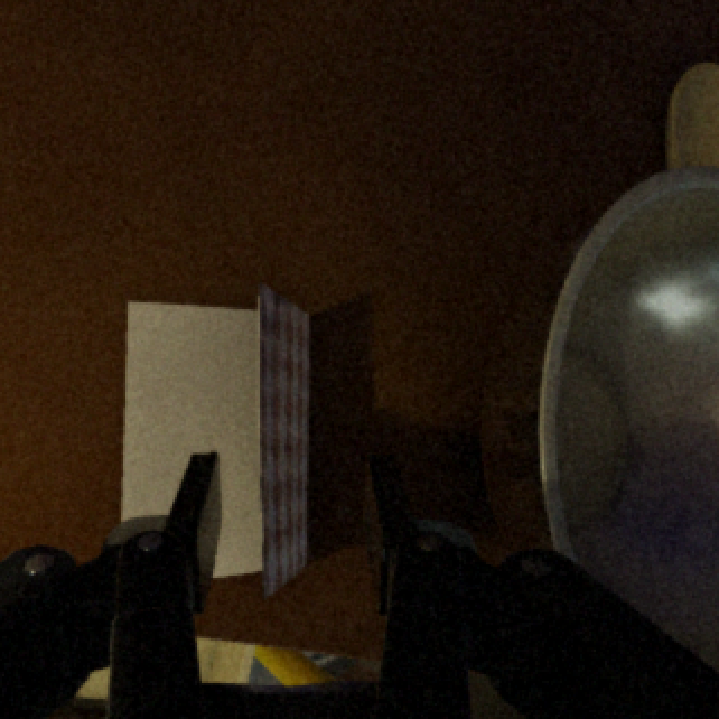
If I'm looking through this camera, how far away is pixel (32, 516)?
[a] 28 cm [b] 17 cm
[b] 17 cm
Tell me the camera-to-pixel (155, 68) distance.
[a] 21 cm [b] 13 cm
[a] 21 cm
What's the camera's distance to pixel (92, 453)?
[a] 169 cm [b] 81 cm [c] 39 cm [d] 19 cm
[d] 19 cm
